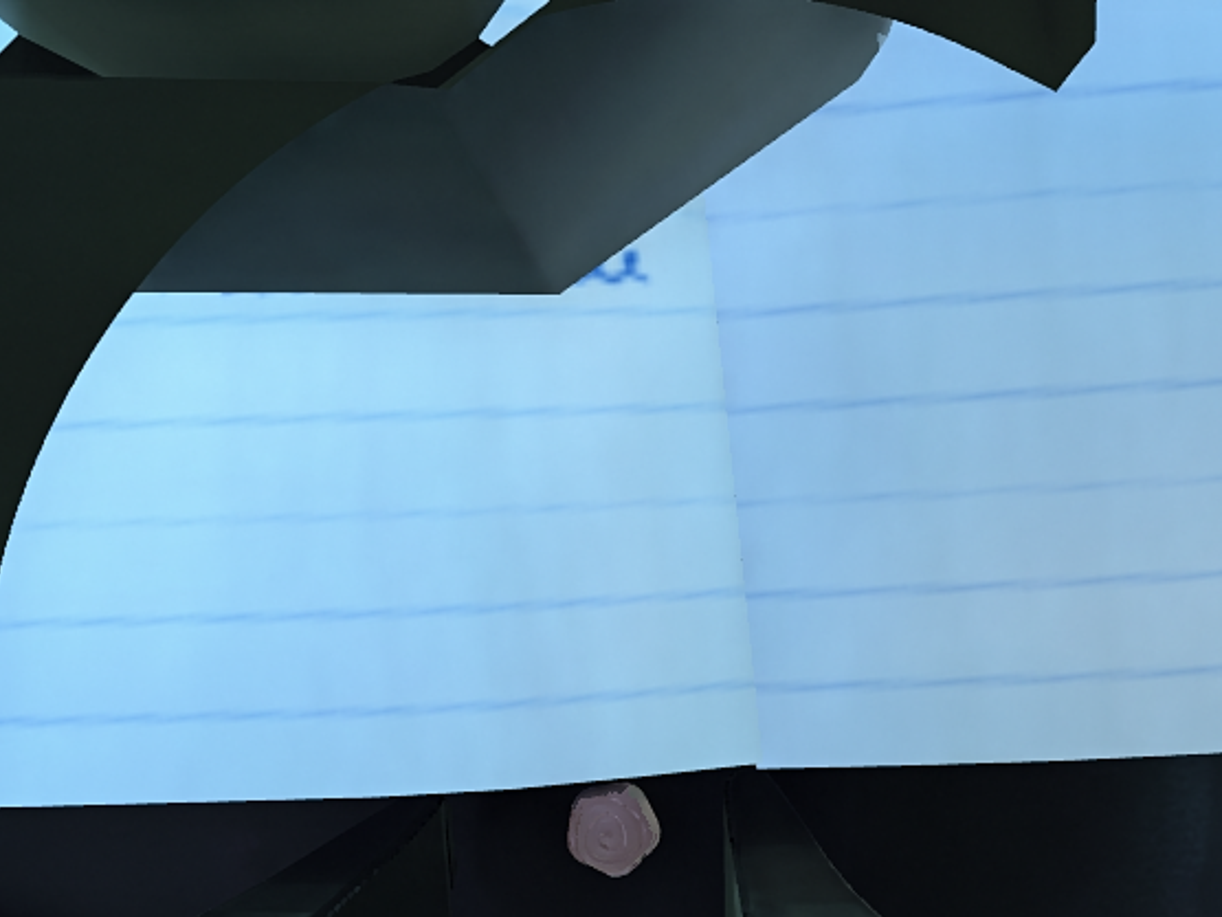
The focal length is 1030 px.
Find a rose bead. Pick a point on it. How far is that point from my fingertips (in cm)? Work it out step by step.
Where the fingertips would meet: pixel (592, 823), depth ≈ 11.3 cm
Rose bead: pixel (614, 843), depth ≈ 11.3 cm
Forward = object depth - fingertip depth = 11.3 - 11.3 = 0.0 cm
Right of the fingertips ≈ 0.2 cm
Down from the fingertips ≈ 0.2 cm
Straight-line distance = sqrt(forward^2 + right^2 + down^2) = sqrt(0.0^2 + 0.2^2 + 0.2^2) = 0.3 cm
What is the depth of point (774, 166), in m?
0.081
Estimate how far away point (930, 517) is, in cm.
8.1
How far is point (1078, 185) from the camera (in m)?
0.079
